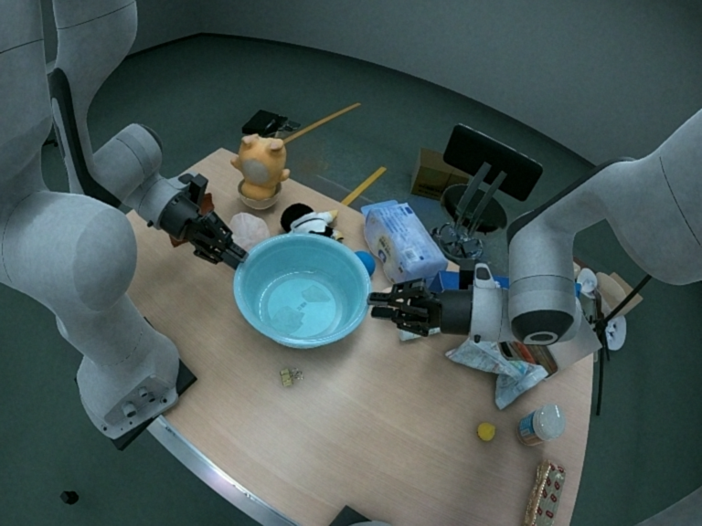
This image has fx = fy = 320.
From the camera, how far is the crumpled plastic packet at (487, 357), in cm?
Looks like 57.7 cm.

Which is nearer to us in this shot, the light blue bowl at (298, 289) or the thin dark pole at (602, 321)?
The light blue bowl sits closer.

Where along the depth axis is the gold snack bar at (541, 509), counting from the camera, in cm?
38.2 cm from the camera.

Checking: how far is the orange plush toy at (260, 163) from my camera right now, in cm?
Approximately 66.2 cm.

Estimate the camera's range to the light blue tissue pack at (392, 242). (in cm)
Roughly 66.3 cm from the viewpoint.

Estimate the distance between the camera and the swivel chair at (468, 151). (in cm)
It's 91.8 cm away.

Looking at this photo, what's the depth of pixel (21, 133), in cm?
It's about 13.3 cm away.

